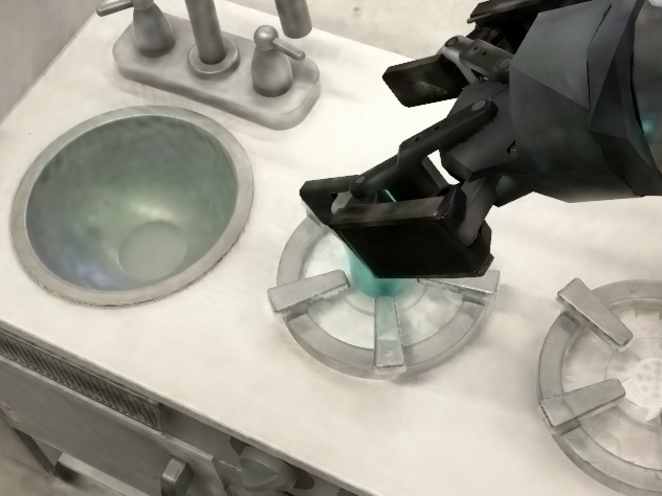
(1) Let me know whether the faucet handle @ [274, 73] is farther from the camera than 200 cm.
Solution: No.
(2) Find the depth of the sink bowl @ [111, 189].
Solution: Roughly 78.4 cm.
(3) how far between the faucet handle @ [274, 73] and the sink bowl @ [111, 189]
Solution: Roughly 15.5 cm.
